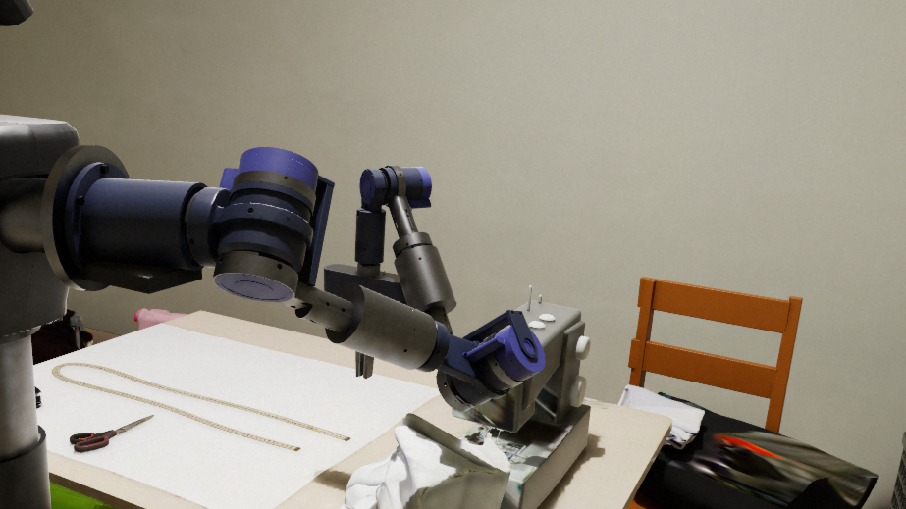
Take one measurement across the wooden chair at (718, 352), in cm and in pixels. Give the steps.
Real size ~ 39.4 cm
Edges: (636, 338), (790, 365)
Size in the image = sqrt((790 - 636)**2 + (365 - 338)**2) = 156 px
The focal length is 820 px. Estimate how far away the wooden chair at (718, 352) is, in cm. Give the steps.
Distance from the camera = focal length * real size / size in the image = 820 * 39.4 / 156 = 207.1 cm
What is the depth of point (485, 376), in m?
1.120
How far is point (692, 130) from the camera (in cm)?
279.8
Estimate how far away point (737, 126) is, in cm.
272.8
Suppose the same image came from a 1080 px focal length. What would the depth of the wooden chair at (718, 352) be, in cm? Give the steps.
Distance from the camera = focal length * real size / size in the image = 1080 * 39.4 / 156 = 272.8 cm
